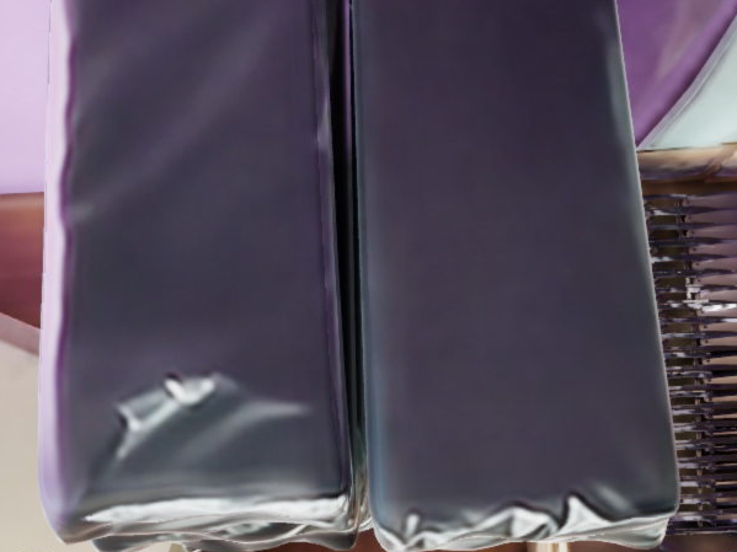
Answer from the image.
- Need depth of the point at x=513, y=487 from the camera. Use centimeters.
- 16.9 centimeters
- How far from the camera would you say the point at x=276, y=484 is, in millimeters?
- 172 millimeters
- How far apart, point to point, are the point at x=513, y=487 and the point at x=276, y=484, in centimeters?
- 5.5 centimeters
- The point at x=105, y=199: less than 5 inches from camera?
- no
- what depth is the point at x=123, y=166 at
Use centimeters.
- 18.6 centimeters
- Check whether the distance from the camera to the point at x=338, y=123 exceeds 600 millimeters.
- no
